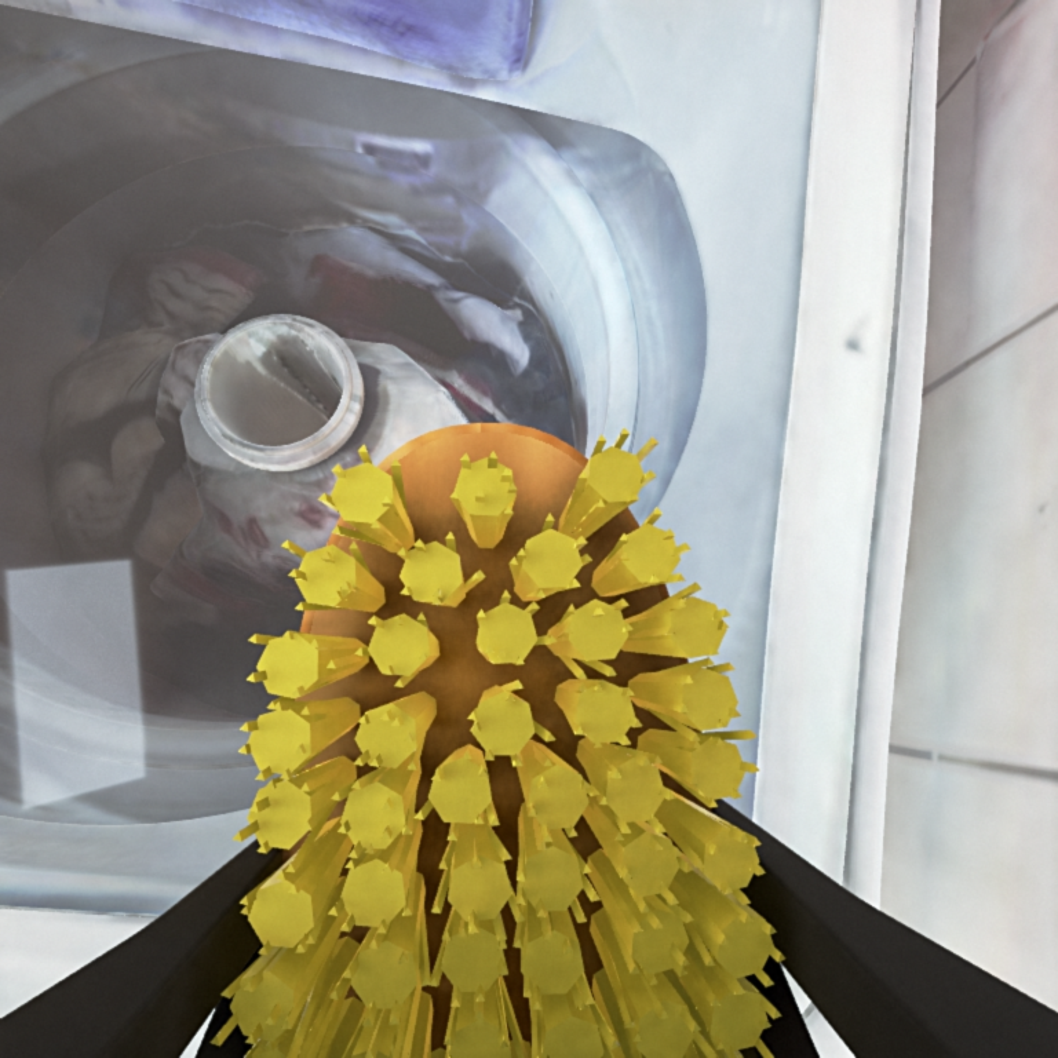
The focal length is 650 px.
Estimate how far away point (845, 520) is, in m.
0.250
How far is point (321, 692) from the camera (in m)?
0.090
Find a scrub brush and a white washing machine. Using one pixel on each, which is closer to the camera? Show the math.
Scrub brush: pixel (418, 835), depth ≈ 8.5 cm
White washing machine: pixel (901, 376), depth ≈ 25.7 cm
Depths: 8.5 < 25.7
Closer: scrub brush
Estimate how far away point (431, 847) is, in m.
0.090
